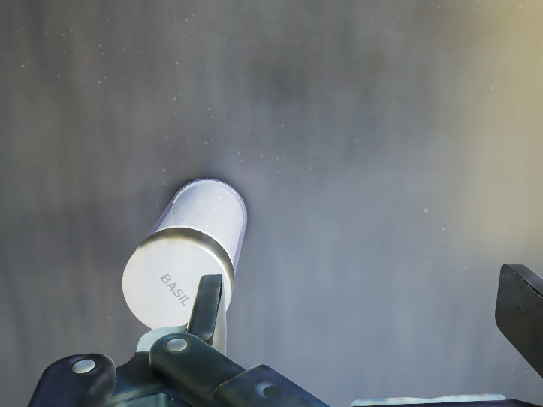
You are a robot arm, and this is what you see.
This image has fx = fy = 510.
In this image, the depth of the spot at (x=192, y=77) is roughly 0.270 meters.
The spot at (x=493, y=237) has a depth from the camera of 0.293 meters.
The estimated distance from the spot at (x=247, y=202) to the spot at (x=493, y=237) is 0.144 meters.
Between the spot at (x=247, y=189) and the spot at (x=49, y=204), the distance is 0.115 meters.
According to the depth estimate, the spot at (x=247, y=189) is 0.289 meters from the camera.
